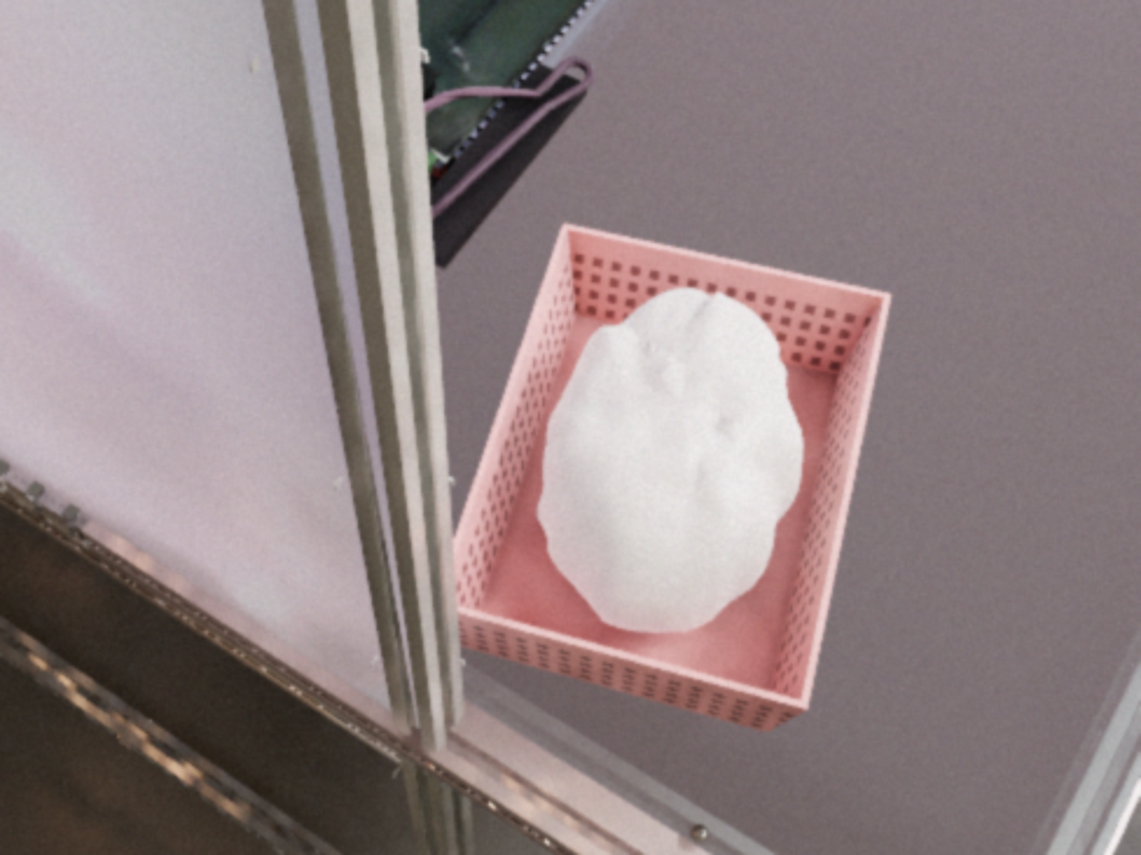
(1) How wide should I open the fingers to get around the white bag (inches)? Round it. Digits only.
Solution: 6
(2) What's your best estimate of how long the white bag is (inches)? Round it. Digits only.
Solution: 8
